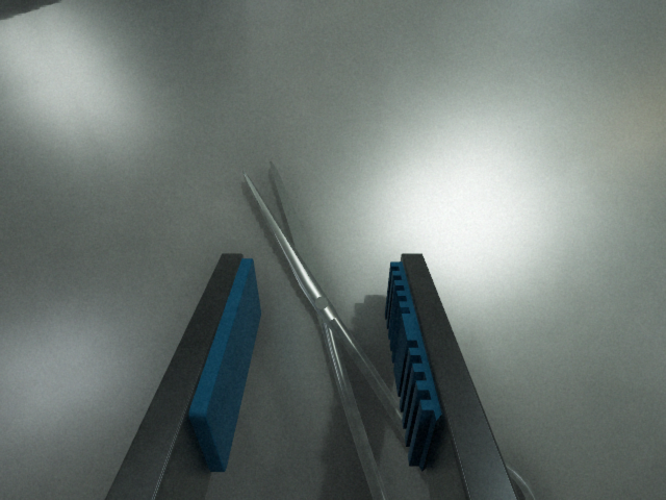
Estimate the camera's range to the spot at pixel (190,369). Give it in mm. Looks like 70mm.
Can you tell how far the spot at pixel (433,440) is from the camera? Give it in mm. It's about 69mm away.
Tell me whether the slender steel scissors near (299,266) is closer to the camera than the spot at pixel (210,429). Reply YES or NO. NO.
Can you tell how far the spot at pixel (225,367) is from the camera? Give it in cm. That's 7.5cm.
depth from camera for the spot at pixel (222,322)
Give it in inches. I'd say 3.2in.
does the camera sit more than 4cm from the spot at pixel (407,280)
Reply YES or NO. YES.
